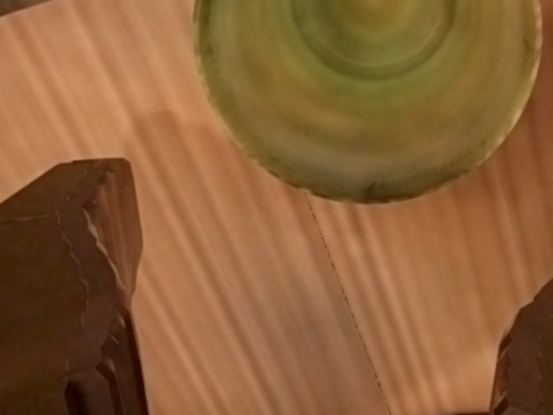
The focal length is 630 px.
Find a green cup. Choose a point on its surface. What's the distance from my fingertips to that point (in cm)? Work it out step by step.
Where the fingertips would meet: at (357, 198), depth ≈ 14.8 cm
Green cup: at (299, 70), depth ≈ 19.5 cm
Forward = object depth − fingertip depth = 19.5 − 14.8 = 4.7 cm
Right of the fingertips ≈ -1.9 cm
Down from the fingertips ≈ -3.7 cm
Distance = √(forward² + right² + down²) = √(4.7² + (-1.9)² + (-3.7)²) = 6.3 cm
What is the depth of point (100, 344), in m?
0.067
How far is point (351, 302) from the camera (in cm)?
26.0
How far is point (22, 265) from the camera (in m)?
0.083
